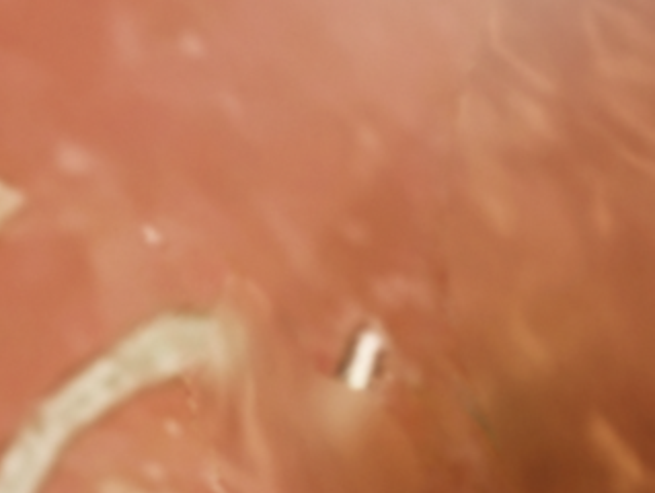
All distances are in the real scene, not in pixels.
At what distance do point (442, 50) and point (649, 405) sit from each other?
6.0cm

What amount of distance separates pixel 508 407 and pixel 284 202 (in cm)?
4.5

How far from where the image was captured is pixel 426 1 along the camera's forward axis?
0.14 m

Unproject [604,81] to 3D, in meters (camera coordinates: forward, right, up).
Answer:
(0.146, 0.039, 0.023)

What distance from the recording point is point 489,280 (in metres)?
0.15

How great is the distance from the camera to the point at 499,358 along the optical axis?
0.489 feet

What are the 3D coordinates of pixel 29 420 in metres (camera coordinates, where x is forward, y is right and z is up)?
(0.151, -0.044, -0.026)

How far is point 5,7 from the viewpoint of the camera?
0.15m

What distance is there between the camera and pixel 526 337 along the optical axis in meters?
0.15

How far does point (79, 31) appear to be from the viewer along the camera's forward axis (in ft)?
0.48

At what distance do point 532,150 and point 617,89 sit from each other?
15 millimetres

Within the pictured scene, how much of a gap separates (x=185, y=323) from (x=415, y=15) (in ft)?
0.18

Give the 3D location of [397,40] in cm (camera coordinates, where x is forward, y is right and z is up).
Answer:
(14.6, 1.0, 2.9)

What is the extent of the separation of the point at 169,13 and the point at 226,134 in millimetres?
19

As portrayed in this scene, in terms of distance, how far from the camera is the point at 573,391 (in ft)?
0.49

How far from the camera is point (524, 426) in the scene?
5.89 inches

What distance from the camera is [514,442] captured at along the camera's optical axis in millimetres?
150
